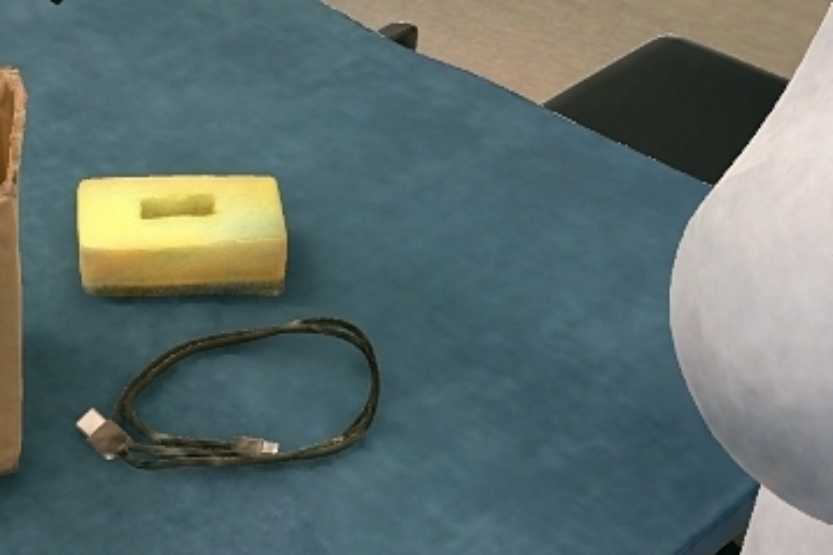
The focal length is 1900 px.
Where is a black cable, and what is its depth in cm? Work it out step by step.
Location: (120, 441)
Edges: (77, 428), (380, 376)
Size in pixels = √((380 − 77)² + (428 − 376)²) = 307 px
True size ≈ 15.3 cm
Depth = focal length × true size ÷ size in pixels = 1900 × 15.3 ÷ 307 = 94.7 cm
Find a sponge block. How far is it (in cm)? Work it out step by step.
Location: (192, 250)
Edges: (79, 235), (286, 235)
Size in pixels = 286 − 79 = 207 px
True size ≈ 11.0 cm
Depth = focal length × true size ÷ size in pixels = 1900 × 11.0 ÷ 207 = 101.0 cm
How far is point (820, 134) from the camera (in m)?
0.414
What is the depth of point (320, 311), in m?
1.026
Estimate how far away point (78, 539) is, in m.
0.876
